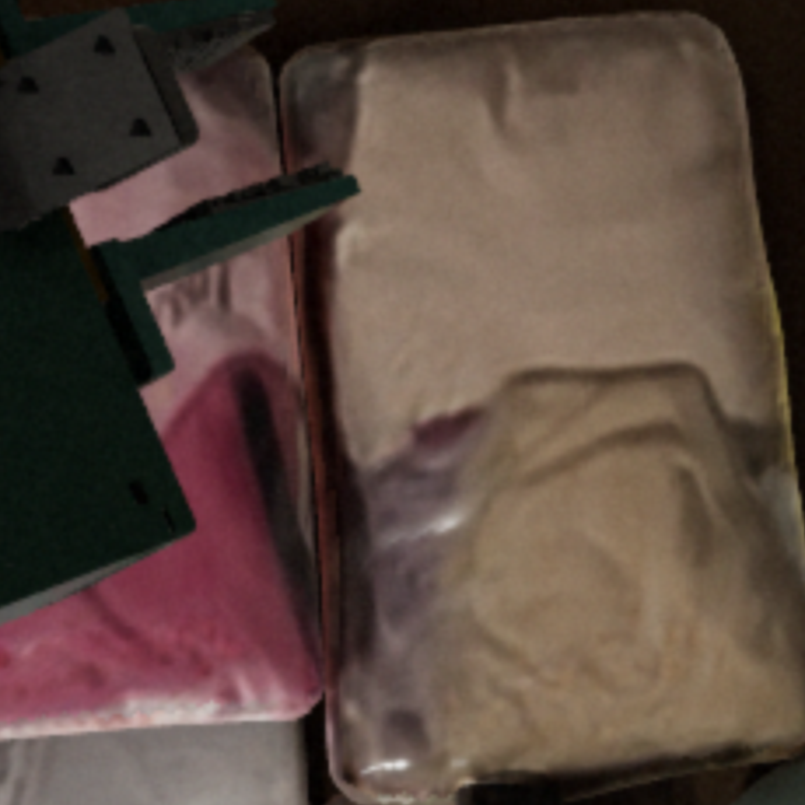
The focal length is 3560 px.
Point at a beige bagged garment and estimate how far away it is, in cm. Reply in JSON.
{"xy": [593, 481], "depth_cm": 88.9}
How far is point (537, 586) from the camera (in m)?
0.893
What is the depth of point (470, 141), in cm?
90.7
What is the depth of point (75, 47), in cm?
62.9
